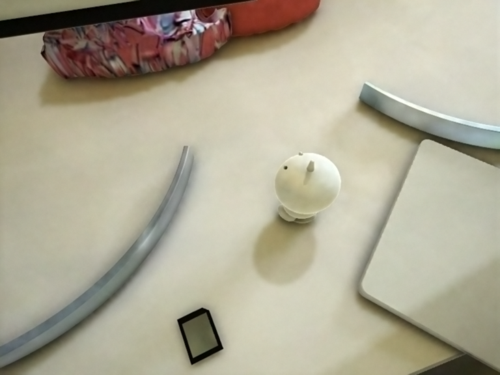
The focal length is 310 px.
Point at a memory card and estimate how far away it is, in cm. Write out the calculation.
Pixel: (206, 333)
Edge pixels: (191, 313), (207, 357)
Size in the image = sqrt((207 - 191)^2 + (357 - 313)^2) = 47 px
True size: about 3.2 cm
Distance = focal length * true size / size in the image = 310 * 3.2 / 47 = 21.1 cm
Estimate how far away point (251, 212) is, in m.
0.271
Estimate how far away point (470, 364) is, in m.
0.289
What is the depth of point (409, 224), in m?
0.248
